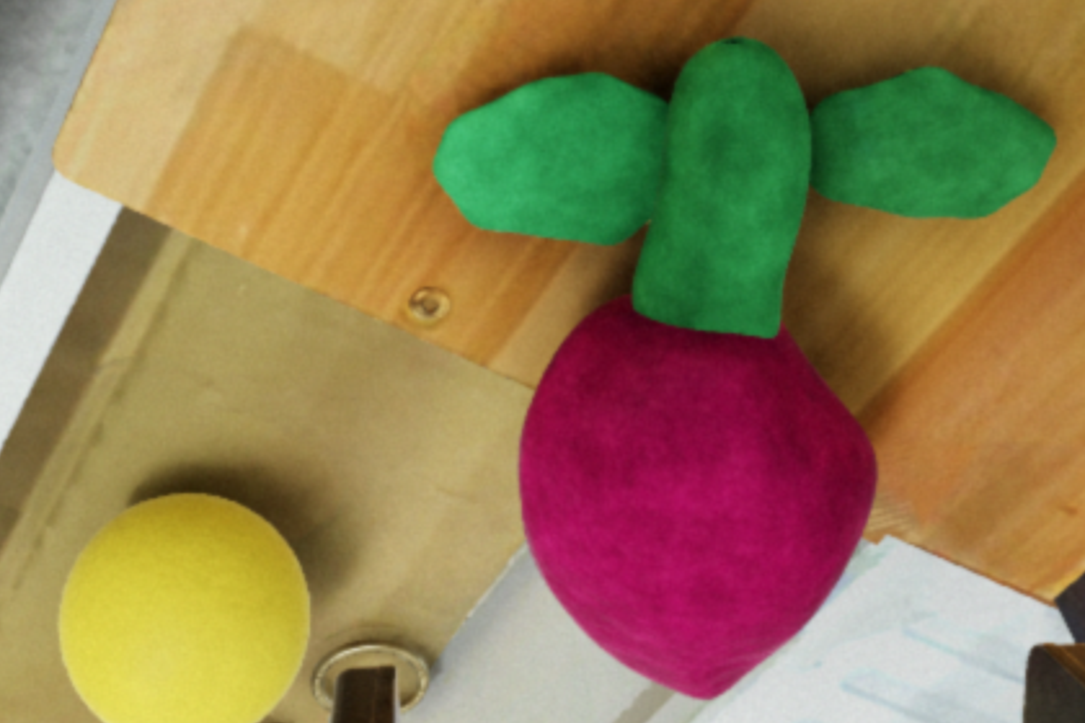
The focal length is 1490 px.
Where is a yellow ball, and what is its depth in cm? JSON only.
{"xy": [174, 569], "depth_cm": 34.6}
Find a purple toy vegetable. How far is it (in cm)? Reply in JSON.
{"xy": [634, 453], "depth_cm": 20.9}
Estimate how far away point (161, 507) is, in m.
0.363
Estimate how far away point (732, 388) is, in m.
0.205
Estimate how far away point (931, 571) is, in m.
0.276
